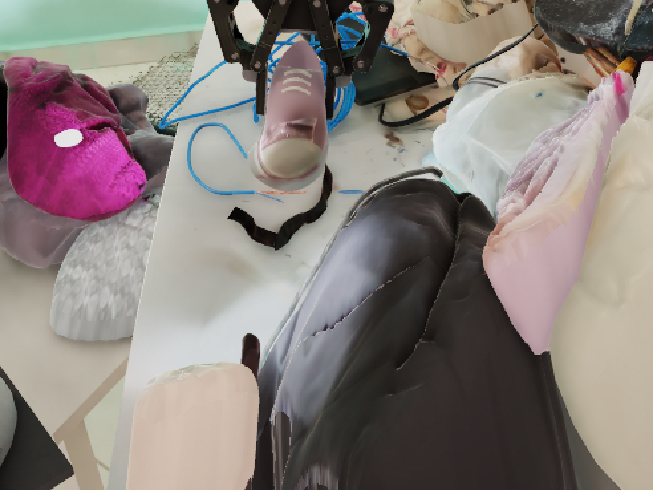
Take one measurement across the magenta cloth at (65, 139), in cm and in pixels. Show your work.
Physical span ≈ 15.8 cm
Endpoints: (6, 142), (127, 136)
Span in pixels = √((127 − 6)² + (142 − 136)²) = 121 px
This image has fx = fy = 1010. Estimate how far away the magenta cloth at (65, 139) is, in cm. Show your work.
Distance = focal length × physical span / span in pixels = 1010 × 15.8 / 121 = 131.9 cm
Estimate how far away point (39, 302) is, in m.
1.450
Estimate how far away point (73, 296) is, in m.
1.339
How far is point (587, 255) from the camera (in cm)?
58.3
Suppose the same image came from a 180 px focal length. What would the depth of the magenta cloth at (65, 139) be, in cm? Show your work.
Distance = focal length × physical span / span in pixels = 180 × 15.8 / 121 = 23.5 cm
